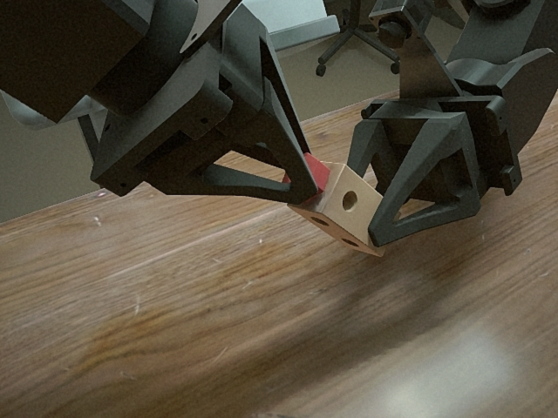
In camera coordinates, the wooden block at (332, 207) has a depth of 0.254 m.
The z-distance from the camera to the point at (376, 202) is 0.275 m.
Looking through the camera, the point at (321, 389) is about 0.313 m away.
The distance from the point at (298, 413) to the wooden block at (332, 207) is 0.139 m.
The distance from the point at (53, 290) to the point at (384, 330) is 0.254 m.
